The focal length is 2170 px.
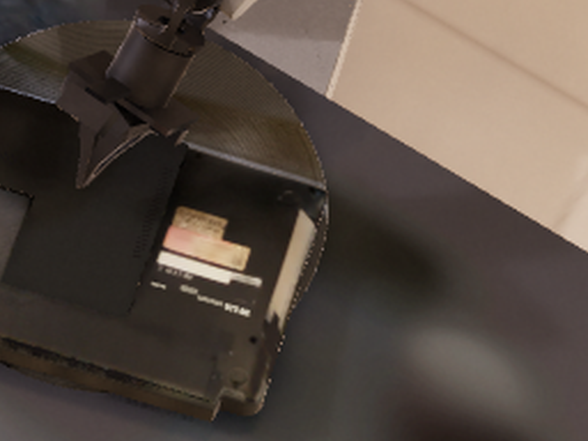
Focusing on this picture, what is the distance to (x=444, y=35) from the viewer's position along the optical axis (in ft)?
9.823

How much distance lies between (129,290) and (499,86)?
1197 mm

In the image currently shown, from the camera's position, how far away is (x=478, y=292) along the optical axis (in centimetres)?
195.4

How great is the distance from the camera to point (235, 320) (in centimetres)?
187.2

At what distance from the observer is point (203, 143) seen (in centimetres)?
198.9

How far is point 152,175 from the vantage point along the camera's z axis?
1.923 m

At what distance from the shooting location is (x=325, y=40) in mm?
2672

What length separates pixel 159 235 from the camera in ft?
6.246

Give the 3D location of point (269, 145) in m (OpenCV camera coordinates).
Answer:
(-0.022, -0.068, 1.996)

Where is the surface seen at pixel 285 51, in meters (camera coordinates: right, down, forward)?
(-0.010, -0.206, 2.657)

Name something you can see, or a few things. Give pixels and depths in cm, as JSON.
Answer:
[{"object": "black laptop", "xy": [235, 288], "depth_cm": 188.7}]

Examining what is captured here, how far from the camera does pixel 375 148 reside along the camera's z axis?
201.0cm
